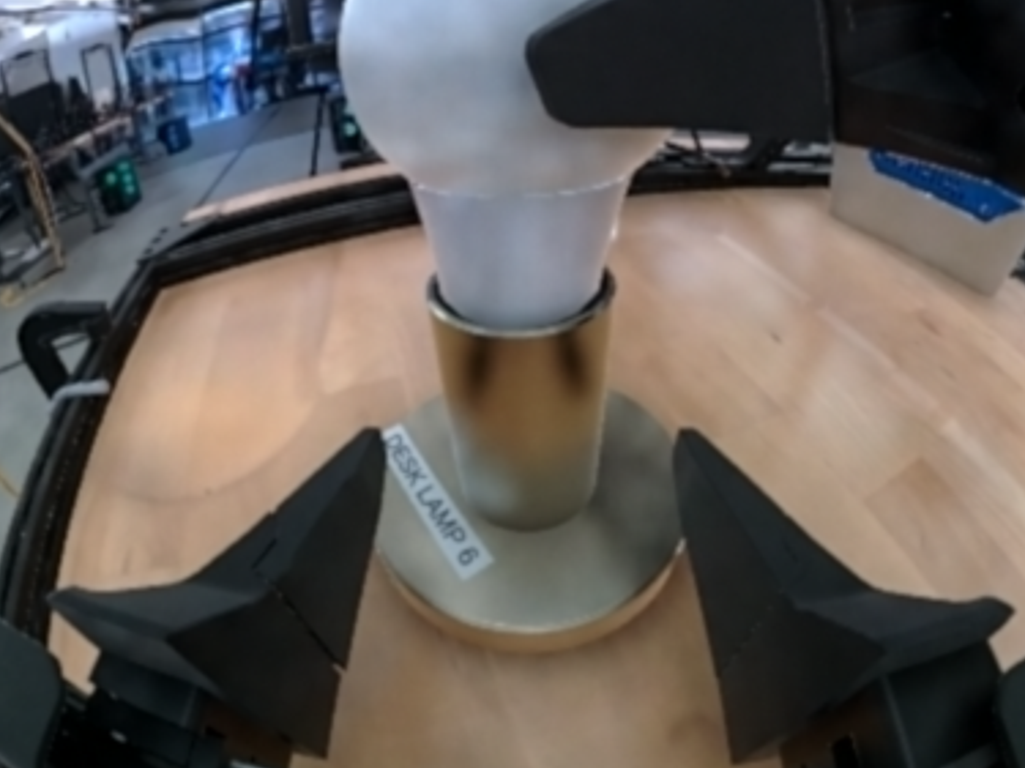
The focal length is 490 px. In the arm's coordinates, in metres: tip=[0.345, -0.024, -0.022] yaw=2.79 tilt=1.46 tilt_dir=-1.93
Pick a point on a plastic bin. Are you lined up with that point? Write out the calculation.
Plastic bin: pixel (851, 187)
Where the gripper would land if it went straight down: (529, 512)
Gap right in the picture: about 0.263 m
Gap up in the picture: about 0.276 m
Picture right, in the arm's axes = (cos(yaw), sin(yaw)) = (cos(2.79), sin(2.79)) = (-0.939, 0.344)
Picture up, in the arm's axes = (-sin(yaw), cos(yaw)) = (-0.344, -0.939)
Move = gap right * picture right + gap up * picture up = 0.263 * (-0.939, 0.344) + 0.276 * (-0.344, -0.939) = (-0.342, -0.169) m
New position = tip + move = (0.345, -0.024) + (-0.342, -0.169) = (0.003, -0.193) m
Length of the move = sqrt((-0.342)^2 + (-0.169)^2) = 0.381 m
Lined up (within 0.02 m)? 0.381 >= 0.02, so no
